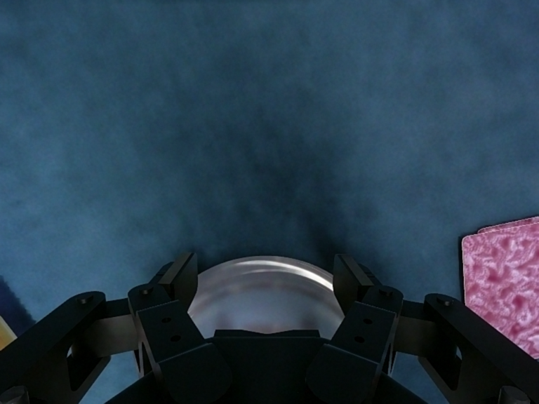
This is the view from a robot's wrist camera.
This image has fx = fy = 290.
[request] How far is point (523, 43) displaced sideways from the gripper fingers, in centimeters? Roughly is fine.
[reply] Right: 13 centimeters
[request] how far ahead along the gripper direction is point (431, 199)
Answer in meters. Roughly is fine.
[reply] Approximately 0.01 meters
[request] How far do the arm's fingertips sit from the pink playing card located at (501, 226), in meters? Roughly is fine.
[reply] Approximately 0.13 meters
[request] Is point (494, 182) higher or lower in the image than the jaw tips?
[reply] Higher
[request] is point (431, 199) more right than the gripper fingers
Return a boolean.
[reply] True
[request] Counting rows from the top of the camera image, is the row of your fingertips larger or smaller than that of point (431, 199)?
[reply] Larger
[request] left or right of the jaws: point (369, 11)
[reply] Right
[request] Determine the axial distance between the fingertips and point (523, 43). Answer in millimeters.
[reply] Approximately 8 millimeters
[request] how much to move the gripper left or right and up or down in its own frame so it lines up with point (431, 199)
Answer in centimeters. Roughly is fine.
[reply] Right: 9 centimeters and up: 4 centimeters
